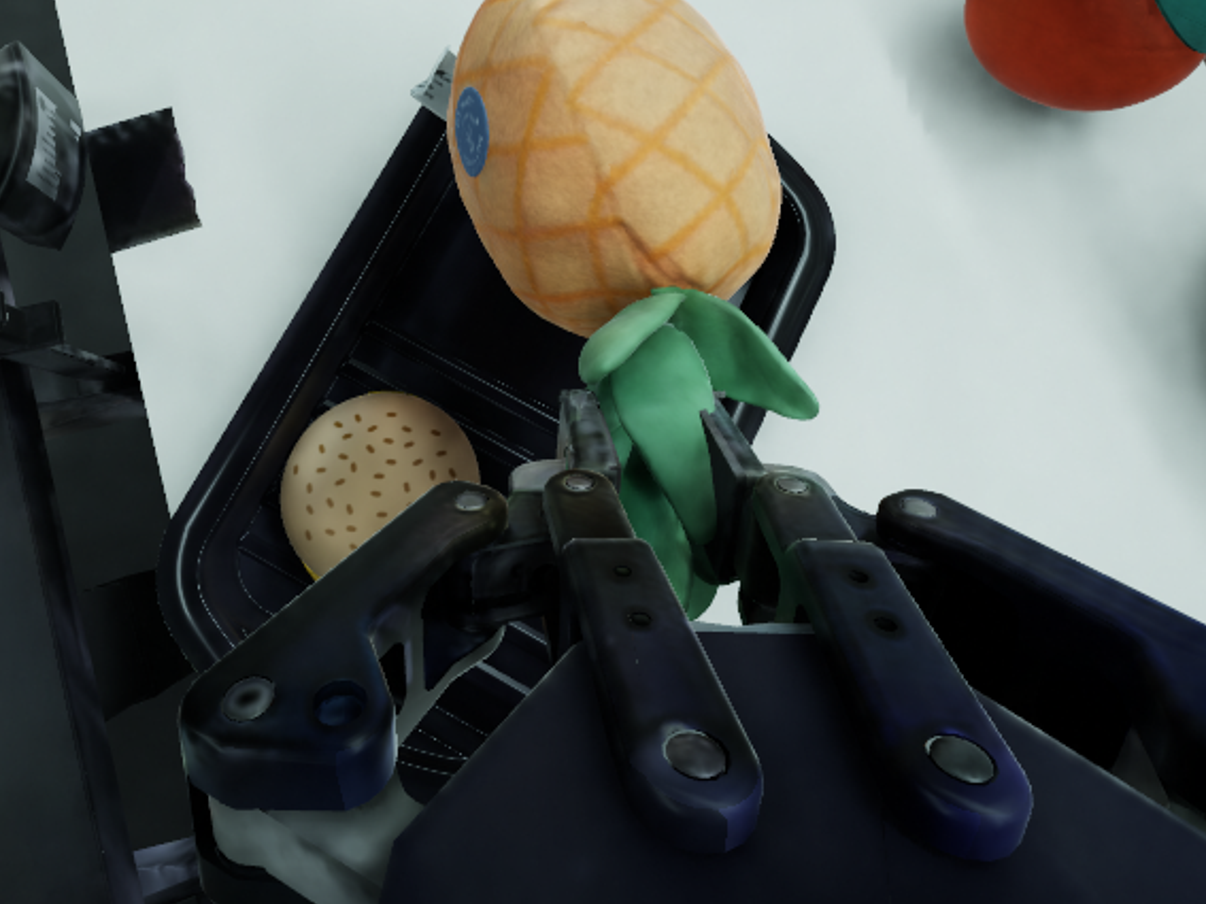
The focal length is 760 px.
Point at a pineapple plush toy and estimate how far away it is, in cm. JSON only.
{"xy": [639, 230], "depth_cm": 16.0}
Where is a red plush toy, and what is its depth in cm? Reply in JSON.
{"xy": [1143, 13], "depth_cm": 23.9}
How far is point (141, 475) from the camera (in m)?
1.01
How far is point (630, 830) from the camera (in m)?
0.07
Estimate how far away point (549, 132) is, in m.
0.16
